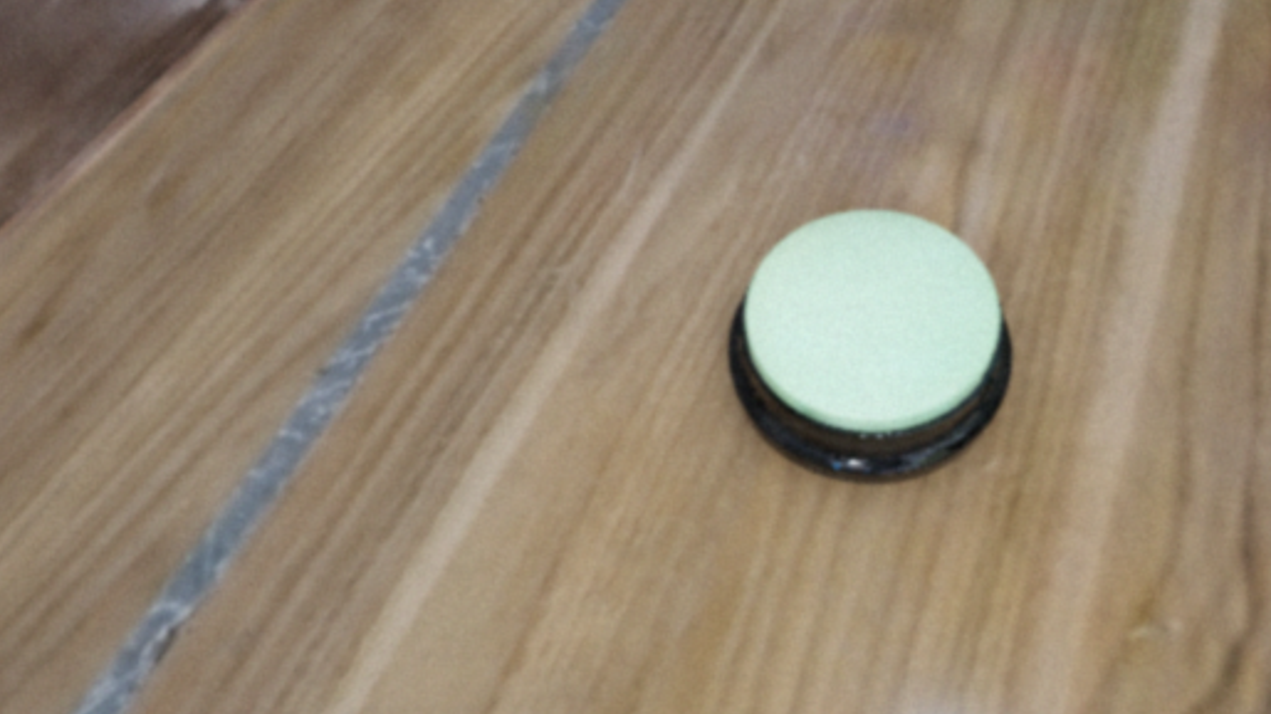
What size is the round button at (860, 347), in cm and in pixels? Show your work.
Actual size ≈ 8.7 cm
Edges: (727, 347), (1010, 347)
Size in the image = 1010 - 727 = 283 px
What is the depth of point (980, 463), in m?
0.19
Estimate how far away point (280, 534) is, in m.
0.22
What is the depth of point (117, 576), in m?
0.23
